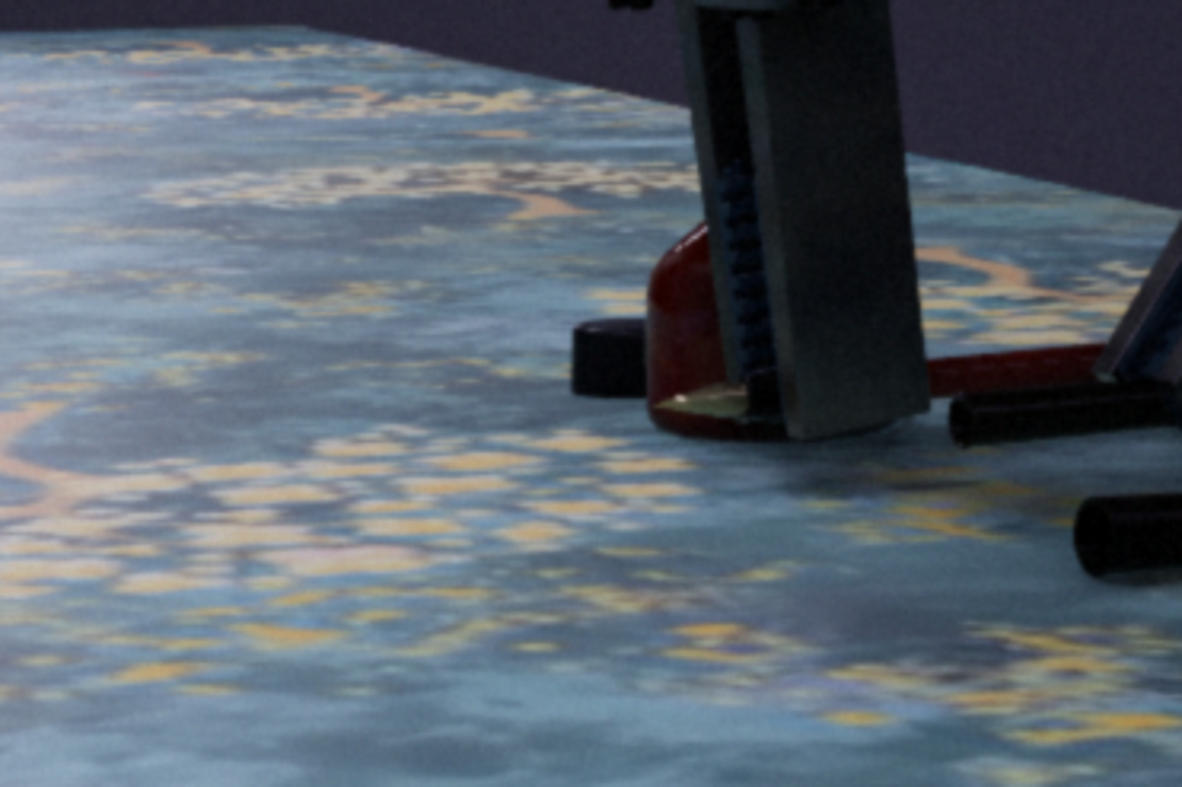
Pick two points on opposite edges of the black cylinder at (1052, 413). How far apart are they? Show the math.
Actual span ≈ 3.4 cm
Edges: (950, 422), (1165, 404)
Apparent span = √((1165 - 950)² + (422 - 404)²) = 216 px
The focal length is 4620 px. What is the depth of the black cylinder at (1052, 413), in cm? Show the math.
Distance from the camera = focal length · actual span / apparent span = 4620 · 3.4 / 216 = 72.7 cm
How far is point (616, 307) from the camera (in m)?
1.060
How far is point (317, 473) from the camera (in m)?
0.789
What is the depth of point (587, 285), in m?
1.114
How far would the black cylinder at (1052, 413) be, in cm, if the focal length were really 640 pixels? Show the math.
Distance from the camera = focal length · actual span / apparent span = 640 · 3.4 / 216 = 10.1 cm
